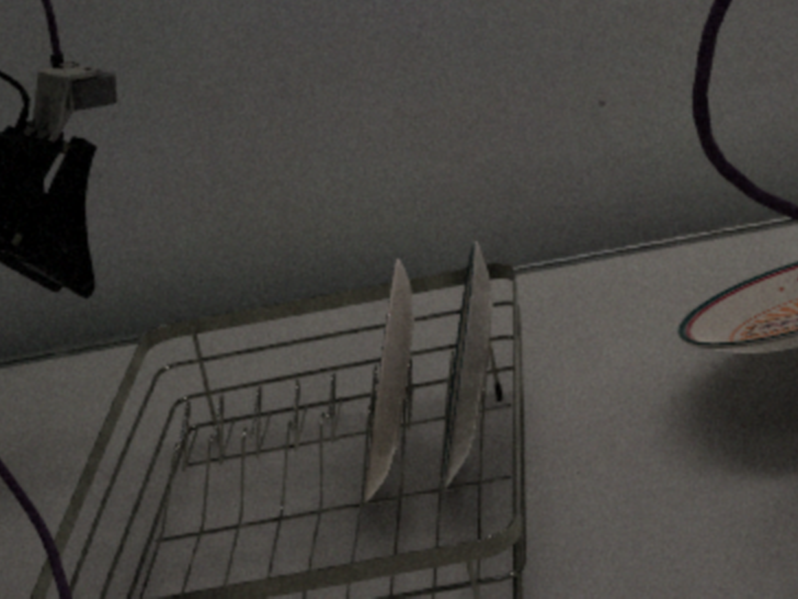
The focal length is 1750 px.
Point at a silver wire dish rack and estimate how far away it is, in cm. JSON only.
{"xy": [435, 558], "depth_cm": 104.6}
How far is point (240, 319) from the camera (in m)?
1.42
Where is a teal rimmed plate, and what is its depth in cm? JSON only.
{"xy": [764, 314], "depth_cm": 137.1}
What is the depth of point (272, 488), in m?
1.37
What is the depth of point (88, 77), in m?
1.35
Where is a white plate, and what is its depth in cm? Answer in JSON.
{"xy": [470, 393], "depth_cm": 122.0}
